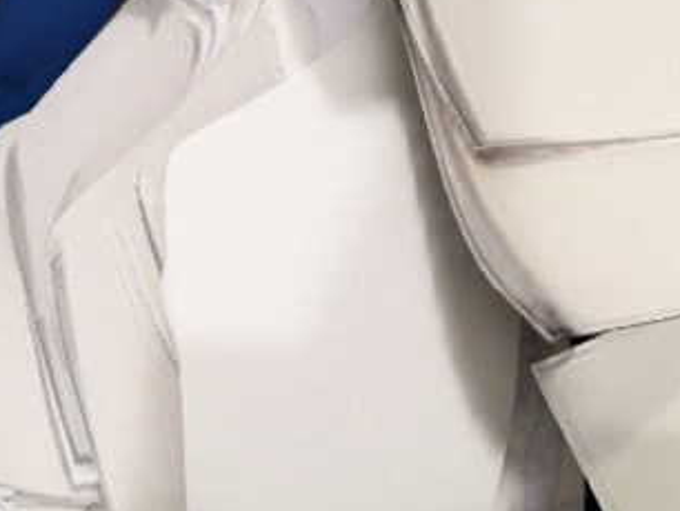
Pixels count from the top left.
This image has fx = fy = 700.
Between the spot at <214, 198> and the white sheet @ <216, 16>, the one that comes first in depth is the spot at <214, 198>.
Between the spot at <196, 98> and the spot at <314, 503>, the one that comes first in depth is the spot at <314, 503>.
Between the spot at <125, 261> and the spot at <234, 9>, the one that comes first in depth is the spot at <125, 261>.
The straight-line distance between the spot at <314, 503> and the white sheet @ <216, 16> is 11.5 centimeters.
